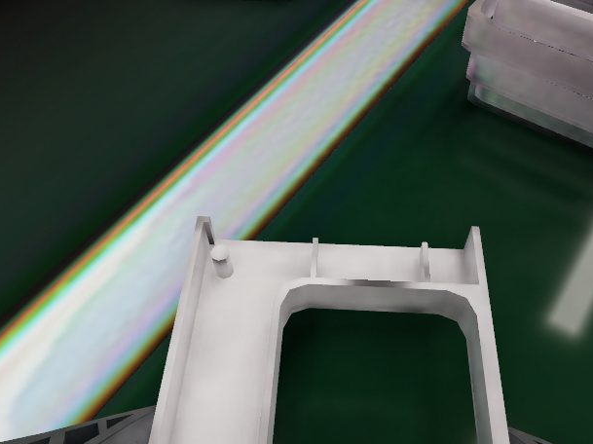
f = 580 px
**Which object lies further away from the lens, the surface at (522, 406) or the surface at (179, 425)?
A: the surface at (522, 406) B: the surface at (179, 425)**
A: the surface at (522, 406)

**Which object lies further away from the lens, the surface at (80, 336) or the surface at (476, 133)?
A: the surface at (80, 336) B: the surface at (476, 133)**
B: the surface at (476, 133)

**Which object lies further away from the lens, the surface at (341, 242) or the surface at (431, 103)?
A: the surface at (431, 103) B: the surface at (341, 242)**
A: the surface at (431, 103)

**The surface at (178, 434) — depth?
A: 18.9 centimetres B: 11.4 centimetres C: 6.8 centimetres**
B: 11.4 centimetres

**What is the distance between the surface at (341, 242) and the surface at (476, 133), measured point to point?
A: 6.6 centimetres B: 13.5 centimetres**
A: 6.6 centimetres

